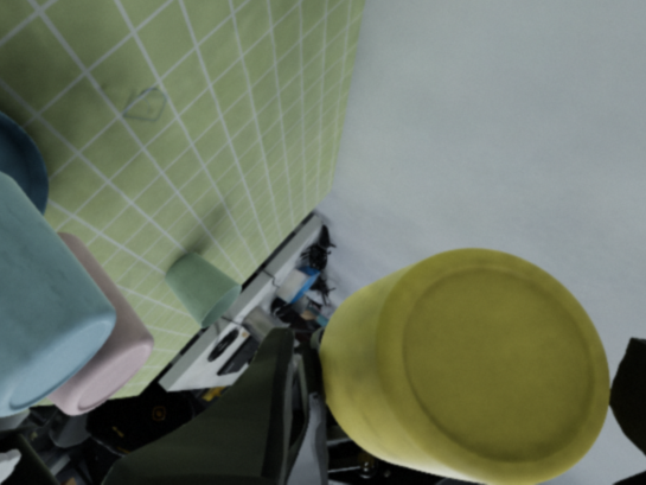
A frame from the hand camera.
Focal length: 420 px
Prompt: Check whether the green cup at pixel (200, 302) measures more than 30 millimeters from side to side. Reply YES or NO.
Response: YES.

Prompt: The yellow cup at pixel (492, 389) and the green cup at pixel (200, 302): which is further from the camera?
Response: The green cup.

